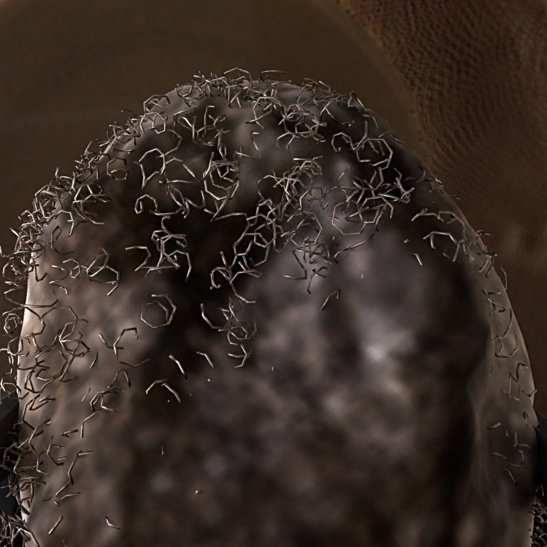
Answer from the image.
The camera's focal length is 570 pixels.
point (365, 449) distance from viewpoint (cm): 7
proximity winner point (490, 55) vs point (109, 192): point (109, 192)
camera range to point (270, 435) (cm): 7
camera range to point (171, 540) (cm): 6
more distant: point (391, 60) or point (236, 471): point (391, 60)
